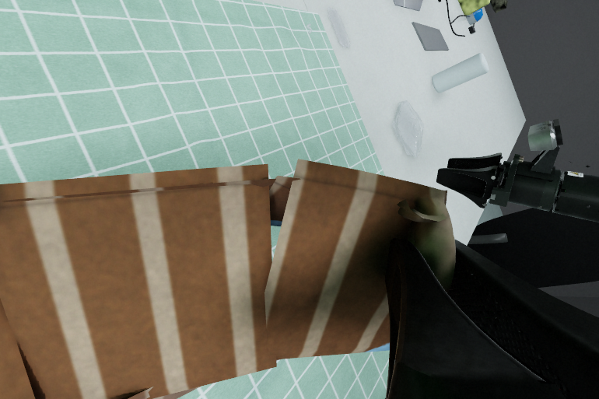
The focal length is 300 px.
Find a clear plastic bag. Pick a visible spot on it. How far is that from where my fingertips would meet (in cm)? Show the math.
Where the fingertips would meet: at (420, 259), depth ≈ 11.7 cm
Clear plastic bag: at (411, 134), depth ≈ 73.4 cm
Ahead = object depth − fingertip depth = 73.4 − 11.7 = 61.7 cm
Right of the fingertips ≈ 22.0 cm
Down from the fingertips ≈ -13.3 cm
Distance = √(ahead² + right² + down²) = √(61.7² + 22.0² + (-13.3)²) = 66.8 cm
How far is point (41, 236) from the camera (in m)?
0.086
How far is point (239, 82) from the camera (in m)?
0.419
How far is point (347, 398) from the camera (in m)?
0.410
